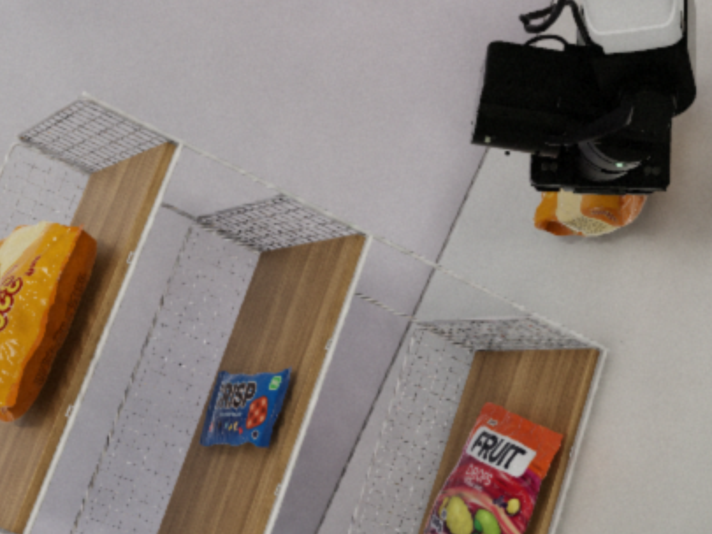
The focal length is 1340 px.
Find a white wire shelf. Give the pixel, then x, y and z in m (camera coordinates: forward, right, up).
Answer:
(306,418), at (0.991, -0.036, -0.112)

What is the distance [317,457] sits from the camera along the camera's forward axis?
1451mm

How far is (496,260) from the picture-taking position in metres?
1.341

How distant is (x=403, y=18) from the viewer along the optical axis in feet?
4.671

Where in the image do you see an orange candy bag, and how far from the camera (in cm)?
[23,297], 92.5 cm

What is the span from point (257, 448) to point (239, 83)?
1.552 feet

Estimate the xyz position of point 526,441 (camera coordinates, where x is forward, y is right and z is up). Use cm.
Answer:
(111.7, 14.3, -14.7)

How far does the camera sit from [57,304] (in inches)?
36.80

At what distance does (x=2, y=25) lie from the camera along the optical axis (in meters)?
1.273

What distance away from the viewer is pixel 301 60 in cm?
138.7

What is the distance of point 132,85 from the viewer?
1325 millimetres

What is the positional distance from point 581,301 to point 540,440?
0.147 meters

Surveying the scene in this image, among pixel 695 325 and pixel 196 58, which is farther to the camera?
pixel 196 58

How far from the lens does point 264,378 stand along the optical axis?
1037 mm

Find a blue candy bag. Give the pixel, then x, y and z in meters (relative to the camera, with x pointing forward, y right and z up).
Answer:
(259, 404), at (1.027, -0.073, -0.105)

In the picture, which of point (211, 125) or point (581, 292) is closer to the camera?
point (581, 292)

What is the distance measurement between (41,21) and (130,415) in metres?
0.398

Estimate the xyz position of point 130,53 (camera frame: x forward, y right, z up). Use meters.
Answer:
(1.321, -0.220, 0.209)

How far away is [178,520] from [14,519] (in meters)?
0.218

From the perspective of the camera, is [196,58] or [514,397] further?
[196,58]
